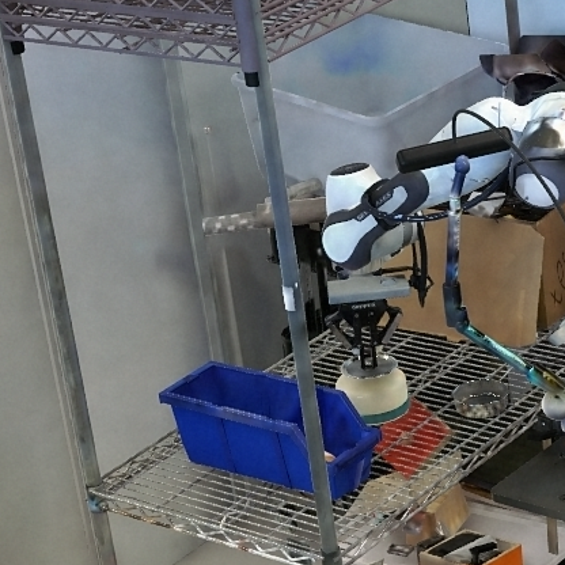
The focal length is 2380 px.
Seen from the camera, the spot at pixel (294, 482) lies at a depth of 3.86 m.
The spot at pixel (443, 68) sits 4.95 m from the camera.
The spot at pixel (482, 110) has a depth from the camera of 3.59 m.
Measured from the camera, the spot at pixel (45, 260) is 3.79 m away.
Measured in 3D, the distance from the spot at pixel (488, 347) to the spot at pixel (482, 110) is 0.36 m.
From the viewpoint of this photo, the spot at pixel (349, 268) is 3.82 m away.
